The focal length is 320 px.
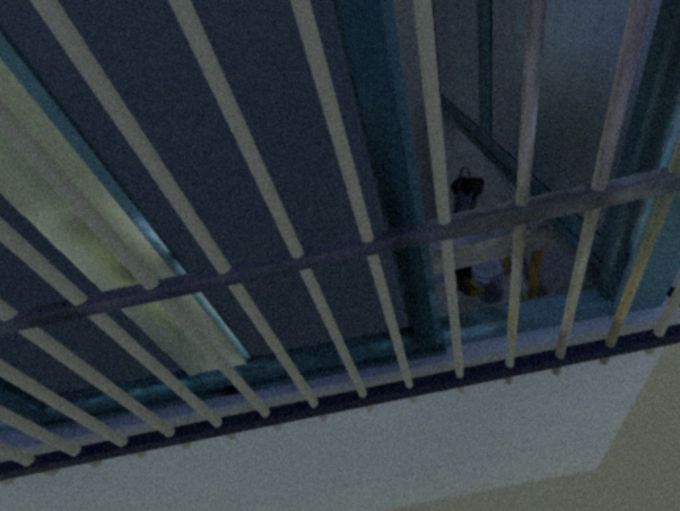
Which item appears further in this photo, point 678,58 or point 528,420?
point 528,420

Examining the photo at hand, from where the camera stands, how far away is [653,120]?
44.1 centimetres

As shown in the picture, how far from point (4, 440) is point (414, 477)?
1.250 metres

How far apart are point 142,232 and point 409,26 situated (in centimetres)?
210.5

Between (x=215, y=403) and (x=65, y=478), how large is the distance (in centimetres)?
59.2

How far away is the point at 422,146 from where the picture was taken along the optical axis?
2418 mm

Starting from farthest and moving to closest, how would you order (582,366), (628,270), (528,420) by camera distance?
1. (528,420)
2. (582,366)
3. (628,270)

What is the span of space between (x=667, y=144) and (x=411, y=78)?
199.0cm

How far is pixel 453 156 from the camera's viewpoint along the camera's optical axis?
6.787 feet

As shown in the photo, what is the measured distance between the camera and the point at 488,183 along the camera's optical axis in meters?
1.465

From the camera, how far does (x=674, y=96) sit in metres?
0.393

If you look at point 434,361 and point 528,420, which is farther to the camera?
point 528,420

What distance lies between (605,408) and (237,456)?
1179 mm

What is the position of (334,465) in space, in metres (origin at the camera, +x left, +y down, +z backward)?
(-0.012, 0.690, -1.189)

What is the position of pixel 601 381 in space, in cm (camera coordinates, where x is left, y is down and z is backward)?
(-78.0, 36.1, -86.9)

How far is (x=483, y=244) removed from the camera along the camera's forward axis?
30.58 inches

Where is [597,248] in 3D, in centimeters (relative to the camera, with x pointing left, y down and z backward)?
(-75.1, -2.4, -80.4)

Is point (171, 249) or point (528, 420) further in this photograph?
point (528, 420)

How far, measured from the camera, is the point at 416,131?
7.658 ft

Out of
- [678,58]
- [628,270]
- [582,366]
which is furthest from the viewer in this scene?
[582,366]

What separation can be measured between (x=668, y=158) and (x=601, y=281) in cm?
36.5

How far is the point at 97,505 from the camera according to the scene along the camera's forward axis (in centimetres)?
131.6

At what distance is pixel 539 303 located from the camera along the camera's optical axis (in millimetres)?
772
